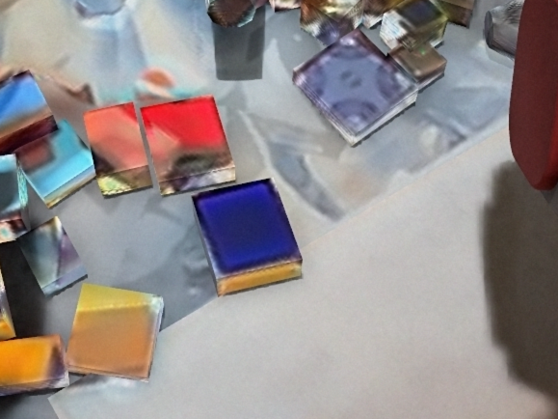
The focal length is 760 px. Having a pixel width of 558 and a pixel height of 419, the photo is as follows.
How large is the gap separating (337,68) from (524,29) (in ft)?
0.251

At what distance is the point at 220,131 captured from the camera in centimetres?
19.1

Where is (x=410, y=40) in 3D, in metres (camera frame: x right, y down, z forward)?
(0.035, -0.045, 0.205)

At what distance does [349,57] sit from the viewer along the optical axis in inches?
8.12

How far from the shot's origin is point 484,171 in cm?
19.2

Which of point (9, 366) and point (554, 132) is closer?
point (554, 132)

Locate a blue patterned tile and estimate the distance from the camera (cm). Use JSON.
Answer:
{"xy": [339, 88], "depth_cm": 20.1}

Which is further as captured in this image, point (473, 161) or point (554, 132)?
point (473, 161)

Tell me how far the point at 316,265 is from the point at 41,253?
63 mm

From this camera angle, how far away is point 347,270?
6.96 inches

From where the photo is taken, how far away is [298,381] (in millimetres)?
163

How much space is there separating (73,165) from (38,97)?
0.019 m

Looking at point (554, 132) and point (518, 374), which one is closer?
point (554, 132)

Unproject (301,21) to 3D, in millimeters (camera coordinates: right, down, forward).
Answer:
(6, -53, 216)

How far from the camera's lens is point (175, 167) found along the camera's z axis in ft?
0.608

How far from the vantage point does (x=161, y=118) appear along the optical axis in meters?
0.193

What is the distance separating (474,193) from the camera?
189 mm

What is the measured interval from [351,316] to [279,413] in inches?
1.08
